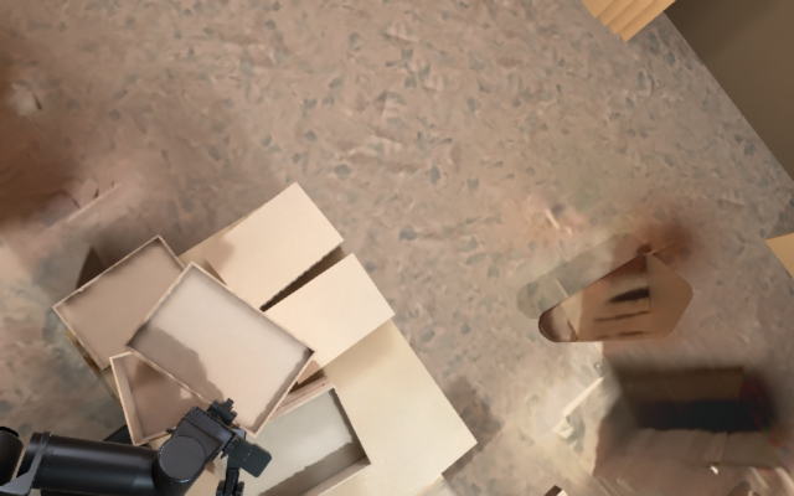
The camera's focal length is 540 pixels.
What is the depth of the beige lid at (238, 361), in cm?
121.6
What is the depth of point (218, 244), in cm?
159.5
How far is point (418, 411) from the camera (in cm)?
174.8
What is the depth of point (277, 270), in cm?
161.9
